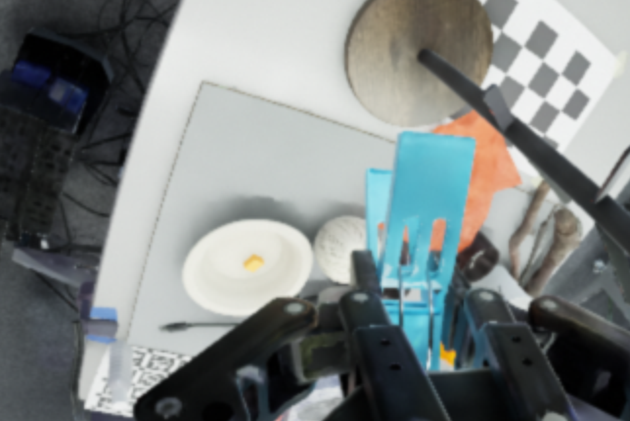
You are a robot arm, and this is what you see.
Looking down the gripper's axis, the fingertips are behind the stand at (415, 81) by 34 cm.
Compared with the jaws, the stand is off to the right.
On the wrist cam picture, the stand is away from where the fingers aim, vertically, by 7 cm up.
